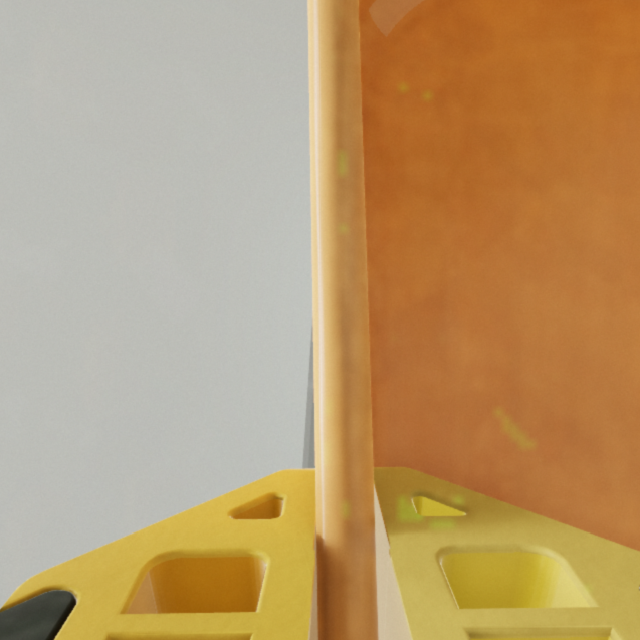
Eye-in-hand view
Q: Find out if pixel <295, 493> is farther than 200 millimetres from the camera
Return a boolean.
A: False
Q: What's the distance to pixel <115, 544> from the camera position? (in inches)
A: The depth is 2.8 inches.
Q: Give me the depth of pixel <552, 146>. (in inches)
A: It's about 6.2 inches away.
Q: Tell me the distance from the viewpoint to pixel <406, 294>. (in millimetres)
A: Roughly 147 millimetres.
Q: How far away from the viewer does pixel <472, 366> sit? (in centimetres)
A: Pixel <472, 366> sits about 14.6 centimetres away.
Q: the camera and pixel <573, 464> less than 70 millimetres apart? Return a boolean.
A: False
